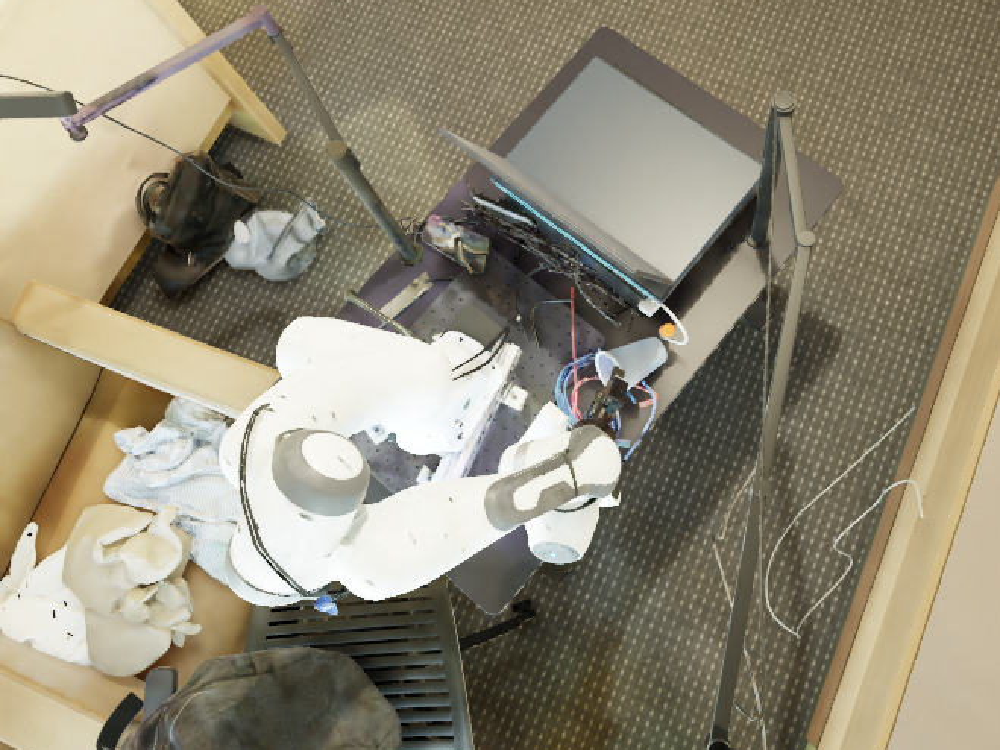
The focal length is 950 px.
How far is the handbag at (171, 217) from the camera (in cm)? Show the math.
Actual size: about 28.5 cm
Endpoints: (136, 193), (223, 253)
Size in pixels = sqrt((223 - 136)^2 + (253 - 193)^2) = 106 px
Depth = focal length * actual size / size in pixels = 950 * 28.5 / 106 = 255.4 cm
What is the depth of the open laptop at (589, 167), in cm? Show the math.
Actual size: about 31.2 cm
Endpoints: (549, 223), (647, 89)
Size in pixels = sqrt((647 - 549)^2 + (223 - 89)^2) = 166 px
Depth = focal length * actual size / size in pixels = 950 * 31.2 / 166 = 178.6 cm
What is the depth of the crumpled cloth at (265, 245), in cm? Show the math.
Actual size: about 28.1 cm
Endpoints: (223, 255), (326, 233)
Size in pixels = sqrt((326 - 223)^2 + (255 - 233)^2) = 105 px
Depth = focal length * actual size / size in pixels = 950 * 28.1 / 105 = 254.2 cm
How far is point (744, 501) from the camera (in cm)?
230.8
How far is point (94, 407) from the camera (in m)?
2.12
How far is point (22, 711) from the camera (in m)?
1.68
